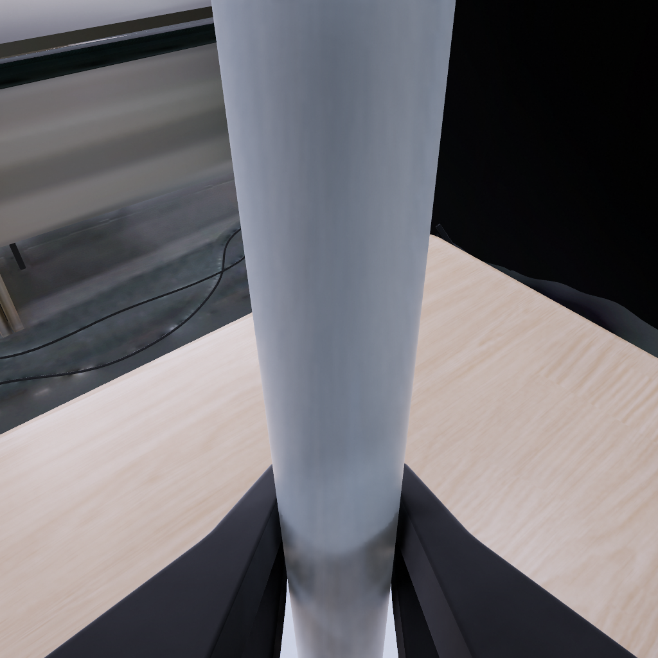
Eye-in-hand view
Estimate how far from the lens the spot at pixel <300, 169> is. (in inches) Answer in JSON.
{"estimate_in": 1.8}
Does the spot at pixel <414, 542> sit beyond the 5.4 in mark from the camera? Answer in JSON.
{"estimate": false}
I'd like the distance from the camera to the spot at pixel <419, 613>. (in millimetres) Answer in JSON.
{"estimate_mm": 95}
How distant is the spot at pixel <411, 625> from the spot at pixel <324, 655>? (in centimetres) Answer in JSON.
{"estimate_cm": 2.6}
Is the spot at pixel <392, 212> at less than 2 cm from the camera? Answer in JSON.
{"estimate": false}
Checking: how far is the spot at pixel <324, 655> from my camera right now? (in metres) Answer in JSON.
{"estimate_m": 0.111}
